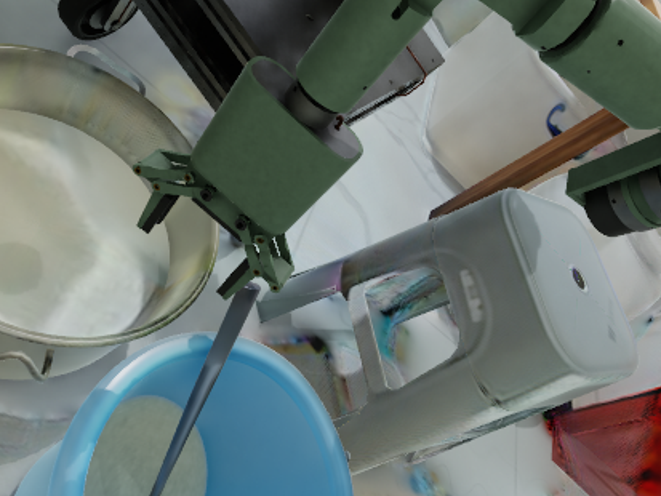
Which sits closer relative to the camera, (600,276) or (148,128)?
(148,128)

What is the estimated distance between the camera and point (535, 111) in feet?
5.295

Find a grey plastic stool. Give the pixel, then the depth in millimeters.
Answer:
(530, 322), 738 millimeters

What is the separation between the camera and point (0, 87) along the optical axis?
78.0cm

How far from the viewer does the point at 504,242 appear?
77.7cm

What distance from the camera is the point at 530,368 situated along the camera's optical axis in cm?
74.1

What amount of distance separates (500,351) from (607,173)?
0.337 metres

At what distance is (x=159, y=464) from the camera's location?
29.18 inches

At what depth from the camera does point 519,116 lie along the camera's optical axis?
1637mm

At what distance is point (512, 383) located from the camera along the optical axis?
2.497ft

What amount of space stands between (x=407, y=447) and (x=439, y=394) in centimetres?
13.0

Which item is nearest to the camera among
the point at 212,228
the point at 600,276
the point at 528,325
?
the point at 528,325

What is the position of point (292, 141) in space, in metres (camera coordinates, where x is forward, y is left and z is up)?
(0.387, 0.025, 0.072)

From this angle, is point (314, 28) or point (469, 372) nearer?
point (469, 372)

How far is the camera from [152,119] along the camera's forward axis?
0.855 meters

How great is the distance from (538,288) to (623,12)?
453mm

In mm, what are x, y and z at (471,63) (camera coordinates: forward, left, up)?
(1868, -468, 607)

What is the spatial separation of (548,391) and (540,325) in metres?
0.098
